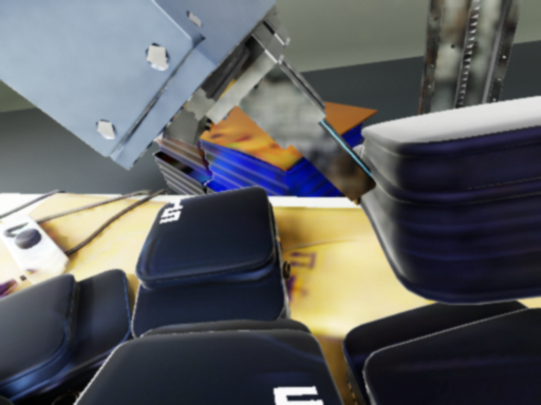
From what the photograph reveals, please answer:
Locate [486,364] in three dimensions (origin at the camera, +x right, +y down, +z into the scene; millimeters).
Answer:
(111, 83, 162)

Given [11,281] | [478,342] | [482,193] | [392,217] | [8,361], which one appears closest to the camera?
[482,193]

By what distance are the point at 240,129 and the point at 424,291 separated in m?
1.278

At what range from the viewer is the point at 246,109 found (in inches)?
5.81

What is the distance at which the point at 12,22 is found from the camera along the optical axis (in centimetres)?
6.8

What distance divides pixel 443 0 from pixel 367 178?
577 mm

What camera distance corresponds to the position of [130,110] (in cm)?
7.8

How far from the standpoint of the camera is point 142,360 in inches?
7.10

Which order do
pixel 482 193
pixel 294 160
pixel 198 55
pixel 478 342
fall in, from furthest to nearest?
pixel 294 160 → pixel 478 342 → pixel 482 193 → pixel 198 55

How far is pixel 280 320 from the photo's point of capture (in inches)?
10.18

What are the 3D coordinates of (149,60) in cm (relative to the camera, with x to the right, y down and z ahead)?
(-2.7, -3.1, 7.0)

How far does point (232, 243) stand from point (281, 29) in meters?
0.203

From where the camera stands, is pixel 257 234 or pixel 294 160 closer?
pixel 257 234

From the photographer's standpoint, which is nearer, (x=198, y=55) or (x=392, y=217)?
(x=198, y=55)

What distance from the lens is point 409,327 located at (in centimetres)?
22.5

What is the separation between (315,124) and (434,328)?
6.64 inches

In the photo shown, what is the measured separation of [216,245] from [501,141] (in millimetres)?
248

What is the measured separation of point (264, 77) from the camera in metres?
0.137

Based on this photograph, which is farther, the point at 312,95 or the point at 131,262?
the point at 131,262

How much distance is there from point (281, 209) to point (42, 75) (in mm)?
382

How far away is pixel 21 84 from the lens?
77 mm

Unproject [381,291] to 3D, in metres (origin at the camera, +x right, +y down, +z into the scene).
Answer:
(0.111, 0.089, 0.313)

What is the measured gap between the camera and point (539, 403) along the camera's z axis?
0.137 m
